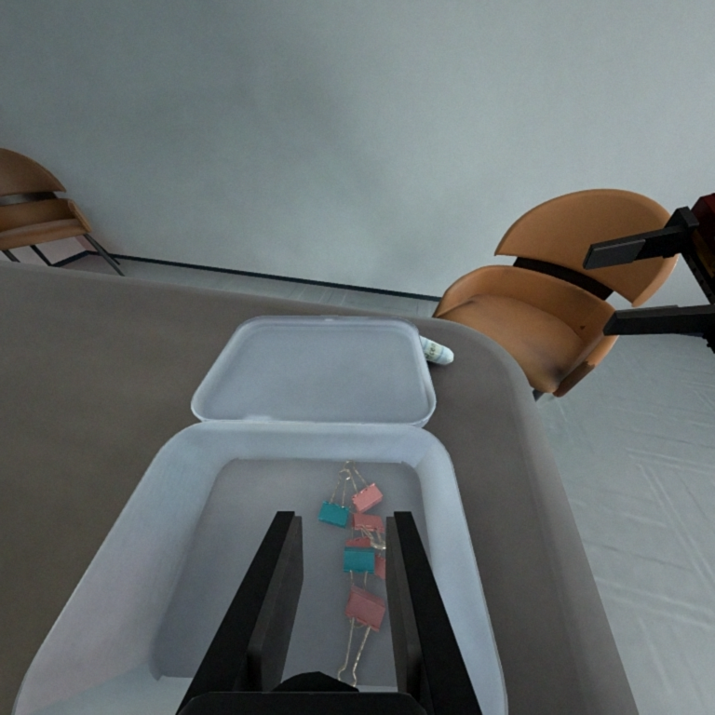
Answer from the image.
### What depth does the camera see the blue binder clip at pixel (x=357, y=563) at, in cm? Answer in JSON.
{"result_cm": 17.6}

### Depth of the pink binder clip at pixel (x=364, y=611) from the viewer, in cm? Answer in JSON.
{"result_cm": 15.9}

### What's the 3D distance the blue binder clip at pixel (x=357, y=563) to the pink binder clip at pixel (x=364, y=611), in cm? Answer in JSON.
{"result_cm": 2.5}

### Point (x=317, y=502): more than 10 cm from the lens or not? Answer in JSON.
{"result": true}

